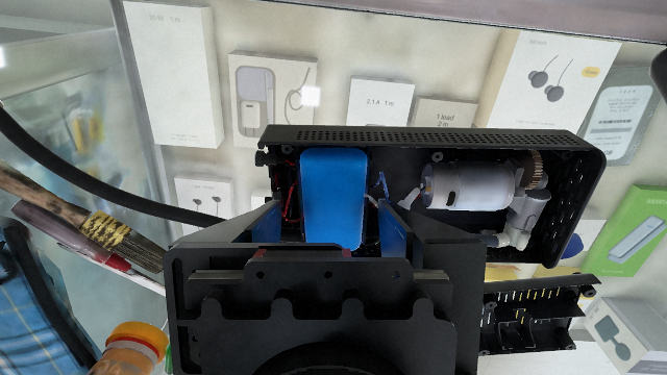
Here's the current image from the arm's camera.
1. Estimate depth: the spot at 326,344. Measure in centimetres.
9.2
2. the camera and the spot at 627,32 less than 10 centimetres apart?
no
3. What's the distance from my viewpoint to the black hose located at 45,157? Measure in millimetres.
185
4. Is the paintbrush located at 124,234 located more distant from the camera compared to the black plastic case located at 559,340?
no
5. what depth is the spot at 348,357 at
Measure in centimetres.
8.7
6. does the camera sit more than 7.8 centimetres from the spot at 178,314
yes
